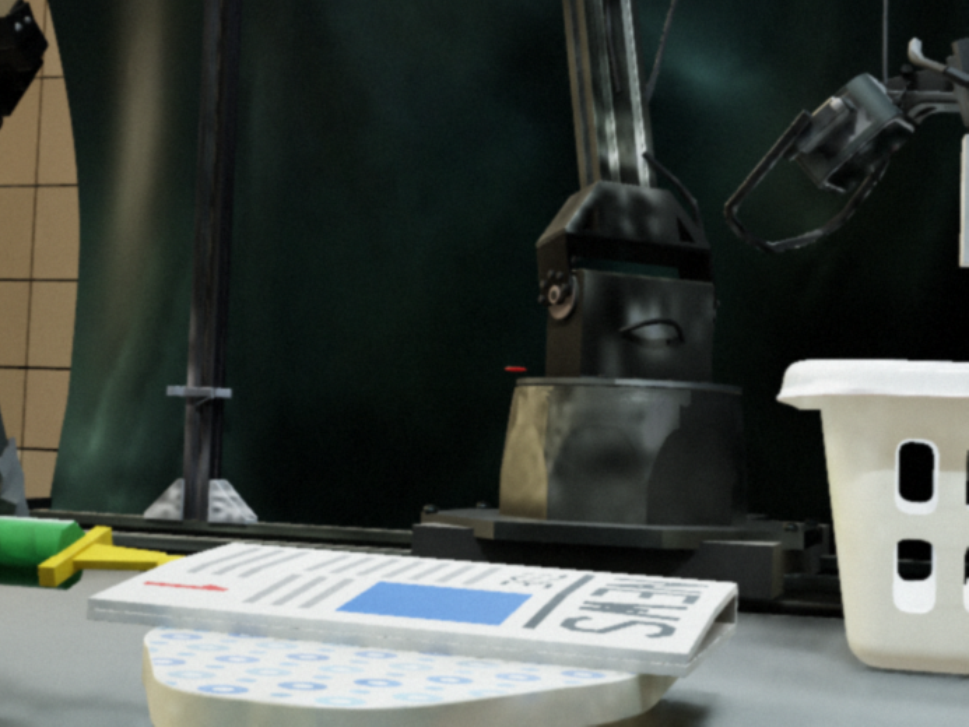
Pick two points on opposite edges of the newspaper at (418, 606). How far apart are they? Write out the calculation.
True size: about 15.0 cm
Opposite edges: (123, 582), (735, 632)
Size in pixels = sqrt((735 - 123)^2 + (632 - 582)^2) = 614 px
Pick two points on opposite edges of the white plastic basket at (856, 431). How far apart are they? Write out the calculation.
True size: about 11.7 cm
Opposite edges: (872, 359), (872, 665)
Size in pixels = 665 - 359 = 306 px
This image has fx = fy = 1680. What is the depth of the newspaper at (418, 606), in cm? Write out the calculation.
Depth = focal length * true size / size in pixels = 1680 * 15.0 / 614 = 41.0 cm
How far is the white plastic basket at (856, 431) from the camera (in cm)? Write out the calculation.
Depth = focal length * true size / size in pixels = 1680 * 11.7 / 306 = 64.2 cm
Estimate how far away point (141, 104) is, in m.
1.254
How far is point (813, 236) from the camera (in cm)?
80.6
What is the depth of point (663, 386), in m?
0.861
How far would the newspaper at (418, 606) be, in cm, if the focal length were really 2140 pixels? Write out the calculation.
Depth = focal length * true size / size in pixels = 2140 * 15.0 / 614 = 52.3 cm
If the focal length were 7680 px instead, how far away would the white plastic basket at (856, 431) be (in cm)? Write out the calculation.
Depth = focal length * true size / size in pixels = 7680 * 11.7 / 306 = 293.6 cm
